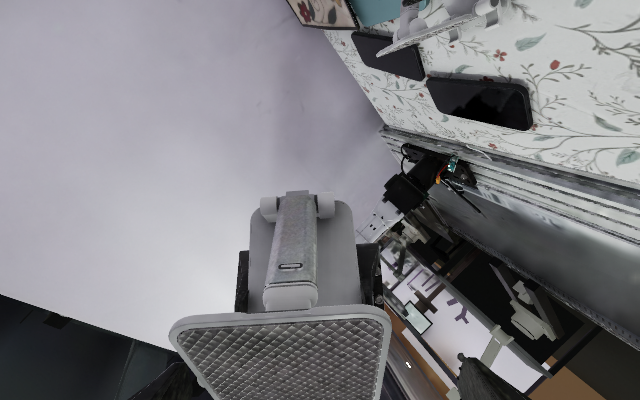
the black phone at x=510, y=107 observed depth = 32.5 centimeters
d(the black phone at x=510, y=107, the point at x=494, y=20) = 12.0 centimeters
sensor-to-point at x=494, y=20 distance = 24.4 centimeters
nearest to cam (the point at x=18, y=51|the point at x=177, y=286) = the point at x=18, y=51
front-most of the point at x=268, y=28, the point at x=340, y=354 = the point at x=340, y=354
